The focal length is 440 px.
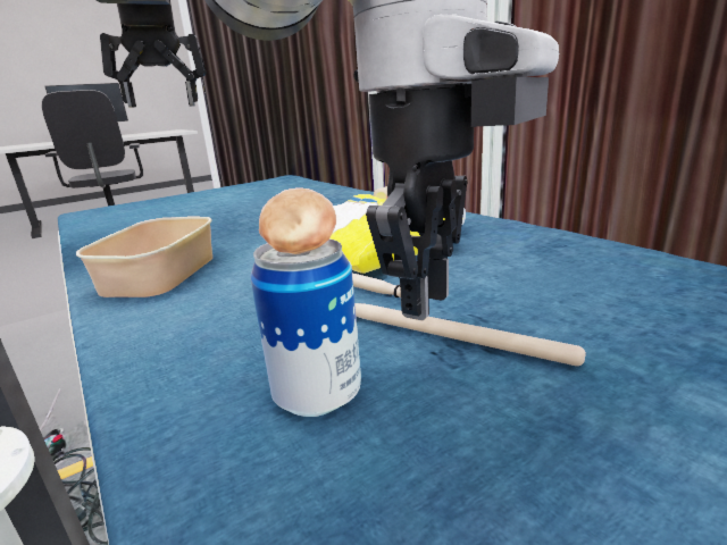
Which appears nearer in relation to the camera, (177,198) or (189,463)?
(189,463)

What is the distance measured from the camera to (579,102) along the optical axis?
734mm

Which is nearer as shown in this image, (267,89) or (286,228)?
(286,228)

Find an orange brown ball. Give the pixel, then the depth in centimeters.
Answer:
[294, 219], 25.3 centimeters

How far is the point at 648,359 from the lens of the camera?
1.092 feet

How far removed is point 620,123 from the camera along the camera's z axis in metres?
0.710

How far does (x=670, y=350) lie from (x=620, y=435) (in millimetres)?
121

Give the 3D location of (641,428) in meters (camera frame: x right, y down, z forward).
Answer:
(0.170, 0.096, 0.268)

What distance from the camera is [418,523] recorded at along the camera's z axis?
8.62 inches

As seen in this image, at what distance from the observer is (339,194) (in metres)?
0.991

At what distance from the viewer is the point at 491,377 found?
1.068ft

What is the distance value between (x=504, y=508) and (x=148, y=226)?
59.7 cm

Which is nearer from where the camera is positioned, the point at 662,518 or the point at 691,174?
the point at 662,518

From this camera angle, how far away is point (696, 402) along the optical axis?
0.286 metres

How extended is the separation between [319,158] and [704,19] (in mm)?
947

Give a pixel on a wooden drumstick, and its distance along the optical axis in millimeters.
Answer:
[364, 281], 484 millimeters

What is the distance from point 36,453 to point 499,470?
2.828 feet

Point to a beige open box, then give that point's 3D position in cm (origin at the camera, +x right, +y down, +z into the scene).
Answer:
[115, 261], at (-28.1, -1.2, 49.6)

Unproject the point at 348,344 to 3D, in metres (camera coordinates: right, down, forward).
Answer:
(-0.010, 0.047, 0.287)

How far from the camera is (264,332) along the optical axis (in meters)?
0.280
